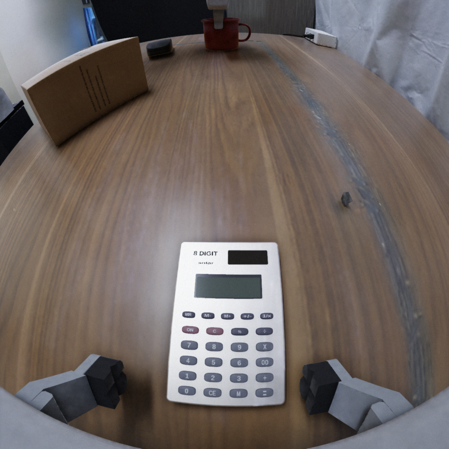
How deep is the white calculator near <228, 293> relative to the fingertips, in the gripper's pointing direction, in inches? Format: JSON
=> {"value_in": 1.2}
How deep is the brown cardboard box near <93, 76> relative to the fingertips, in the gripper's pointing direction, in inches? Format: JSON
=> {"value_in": 4.8}
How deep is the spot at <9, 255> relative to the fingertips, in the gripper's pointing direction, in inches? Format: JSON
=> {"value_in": 2.0}
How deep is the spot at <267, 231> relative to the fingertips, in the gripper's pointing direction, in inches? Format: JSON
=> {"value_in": 2.3}
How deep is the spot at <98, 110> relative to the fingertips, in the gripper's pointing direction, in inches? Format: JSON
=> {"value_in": 6.1}
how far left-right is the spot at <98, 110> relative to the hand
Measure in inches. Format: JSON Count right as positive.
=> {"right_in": -6.2}
